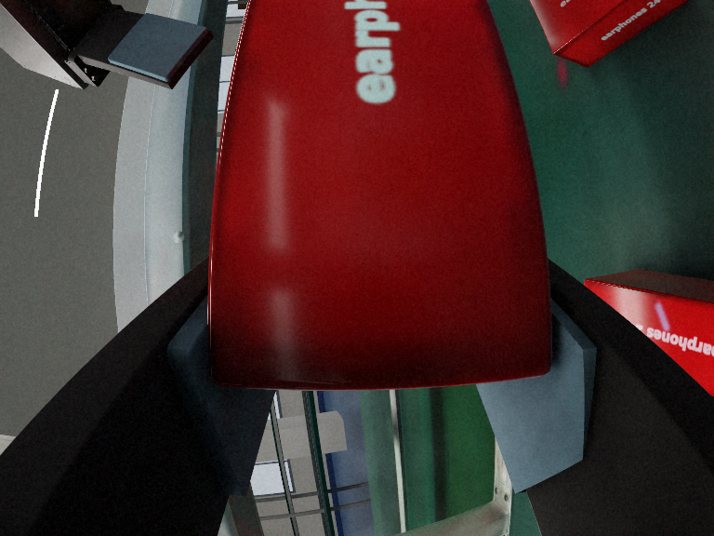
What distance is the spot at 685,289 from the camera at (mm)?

Depth: 117 mm.

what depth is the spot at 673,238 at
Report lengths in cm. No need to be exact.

The camera is 15 cm from the spot at 673,238.

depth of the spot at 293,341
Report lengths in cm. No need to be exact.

It's about 4 cm away.

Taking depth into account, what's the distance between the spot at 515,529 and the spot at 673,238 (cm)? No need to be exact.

Around 36 cm, point to point.

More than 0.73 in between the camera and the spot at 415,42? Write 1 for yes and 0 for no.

1

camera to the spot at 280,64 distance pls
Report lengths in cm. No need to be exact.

Its depth is about 4 cm.

